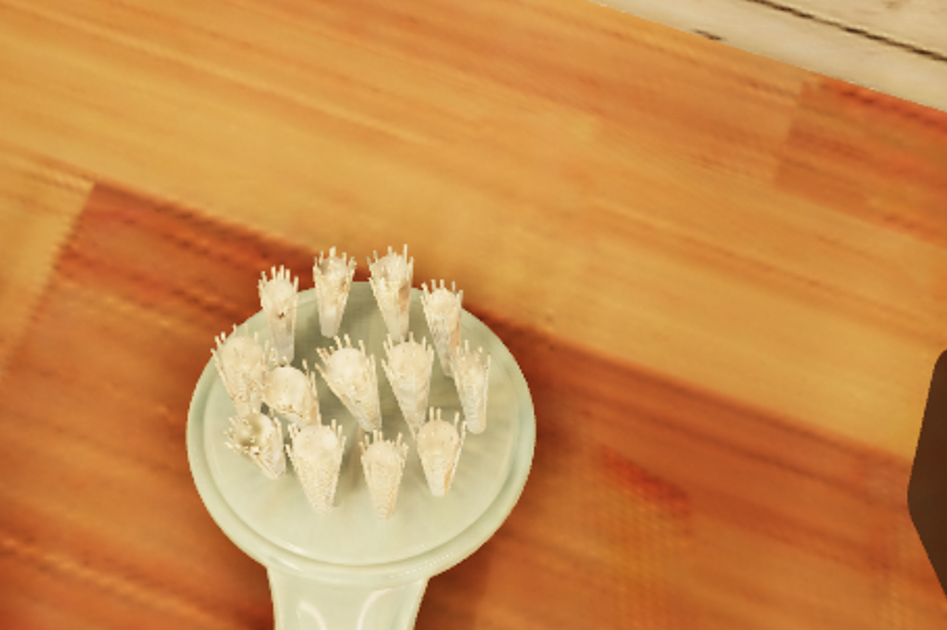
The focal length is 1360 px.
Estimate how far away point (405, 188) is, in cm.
18.2
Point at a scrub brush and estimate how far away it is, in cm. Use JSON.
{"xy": [347, 466], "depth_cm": 15.5}
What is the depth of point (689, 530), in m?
0.169
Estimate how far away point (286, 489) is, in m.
0.153
